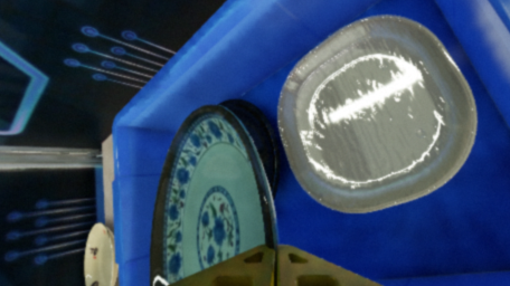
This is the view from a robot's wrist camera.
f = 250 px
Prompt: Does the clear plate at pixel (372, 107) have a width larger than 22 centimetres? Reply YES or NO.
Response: NO

